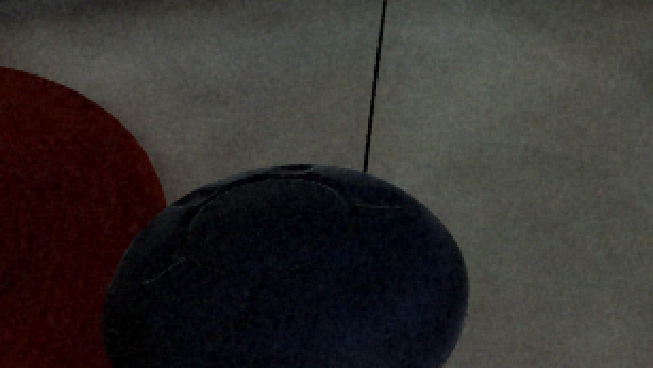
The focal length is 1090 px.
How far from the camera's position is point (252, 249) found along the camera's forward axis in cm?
15.9

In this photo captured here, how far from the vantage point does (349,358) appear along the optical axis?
0.15 meters

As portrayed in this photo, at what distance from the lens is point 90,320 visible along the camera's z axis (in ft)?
0.92

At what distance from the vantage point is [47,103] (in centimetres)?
39.2

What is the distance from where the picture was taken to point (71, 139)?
1.199ft

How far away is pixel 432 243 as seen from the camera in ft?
0.55

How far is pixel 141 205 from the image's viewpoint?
0.32 metres

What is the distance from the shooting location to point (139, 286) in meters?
0.16
